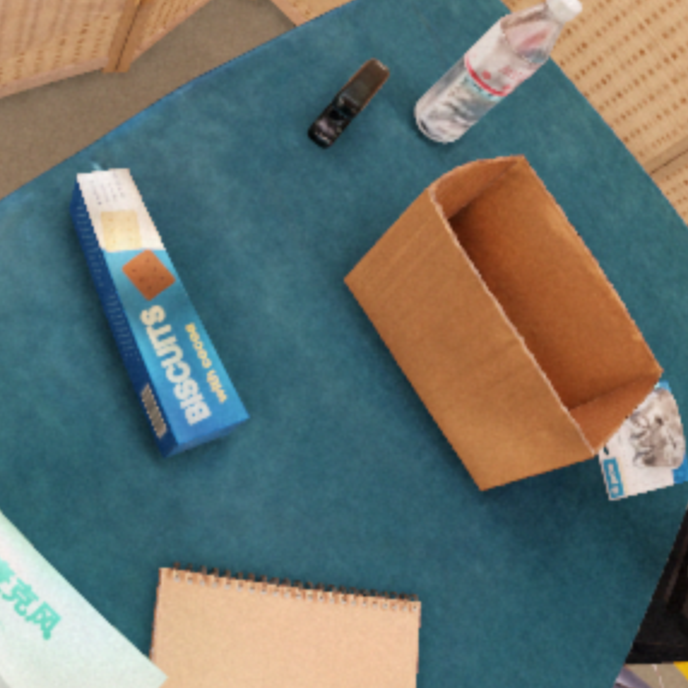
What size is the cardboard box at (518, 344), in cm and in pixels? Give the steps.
True size ≈ 24.1 cm
Endpoints: (420, 195), (592, 457)
Size in the image = √((592 - 420)² + (457 - 195)²) = 313 px
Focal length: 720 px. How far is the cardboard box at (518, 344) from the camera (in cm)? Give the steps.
Distance from the camera = focal length × true size / size in the image = 720 × 24.1 / 313 = 55.4 cm
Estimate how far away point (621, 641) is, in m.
0.69
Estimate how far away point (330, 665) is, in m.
0.51
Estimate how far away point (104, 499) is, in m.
0.47
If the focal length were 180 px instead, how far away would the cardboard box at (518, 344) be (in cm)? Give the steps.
Distance from the camera = focal length × true size / size in the image = 180 × 24.1 / 313 = 13.9 cm
